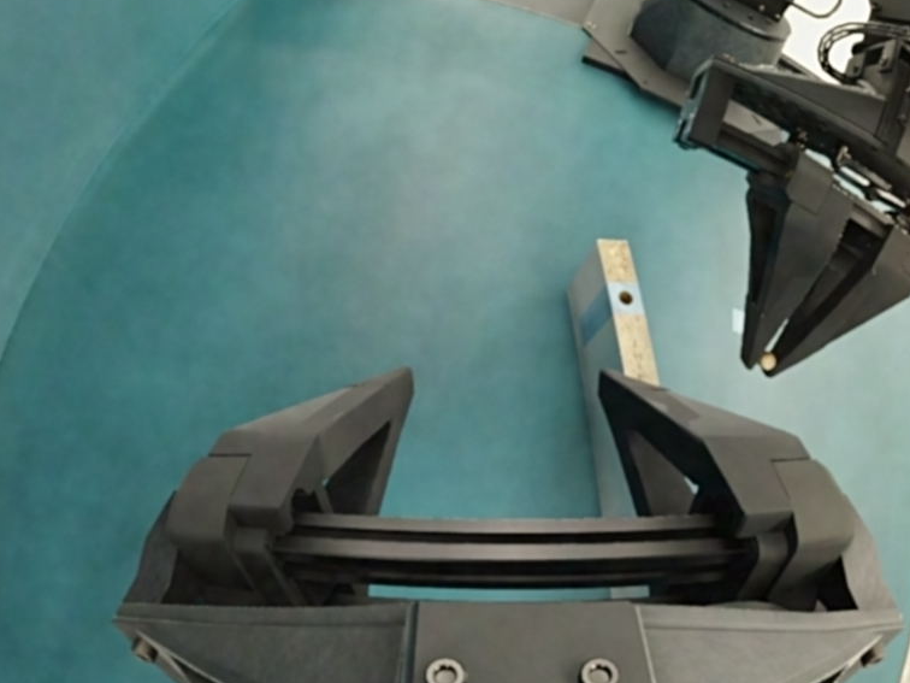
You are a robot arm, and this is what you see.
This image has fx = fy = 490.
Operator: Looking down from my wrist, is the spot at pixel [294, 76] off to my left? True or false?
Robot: True
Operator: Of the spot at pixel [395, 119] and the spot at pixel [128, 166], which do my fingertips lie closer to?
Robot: The spot at pixel [395, 119]
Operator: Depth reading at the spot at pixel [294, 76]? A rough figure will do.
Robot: 29 cm
